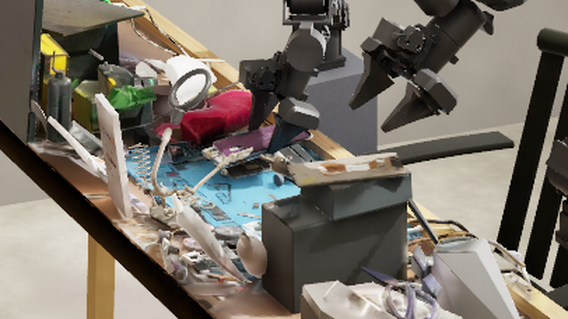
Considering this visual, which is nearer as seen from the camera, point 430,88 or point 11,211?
point 430,88

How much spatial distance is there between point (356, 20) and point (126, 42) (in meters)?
1.515

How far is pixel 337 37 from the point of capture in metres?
4.245

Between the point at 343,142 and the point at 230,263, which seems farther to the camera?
the point at 343,142

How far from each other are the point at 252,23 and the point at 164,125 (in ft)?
5.489

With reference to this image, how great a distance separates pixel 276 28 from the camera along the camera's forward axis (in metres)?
5.713

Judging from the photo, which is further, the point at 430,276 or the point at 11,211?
the point at 11,211

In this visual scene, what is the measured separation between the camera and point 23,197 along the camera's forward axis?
5.555 meters

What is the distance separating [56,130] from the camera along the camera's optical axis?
3.913m

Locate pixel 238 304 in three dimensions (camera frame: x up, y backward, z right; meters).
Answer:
(-0.203, -3.440, -0.064)

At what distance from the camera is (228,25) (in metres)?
5.648

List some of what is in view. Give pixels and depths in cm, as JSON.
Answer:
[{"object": "grey angular block", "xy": [360, 316], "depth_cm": 318.1}, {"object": "grey wedge-shaped box", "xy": [459, 288], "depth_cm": 331.1}]

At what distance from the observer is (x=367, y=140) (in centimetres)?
429.2

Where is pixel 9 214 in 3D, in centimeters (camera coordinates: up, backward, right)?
(-12.4, -549.5, -61.5)

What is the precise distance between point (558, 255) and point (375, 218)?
2.920ft

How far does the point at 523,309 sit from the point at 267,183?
557mm

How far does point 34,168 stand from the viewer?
12.832ft

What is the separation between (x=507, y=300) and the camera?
3.306 m
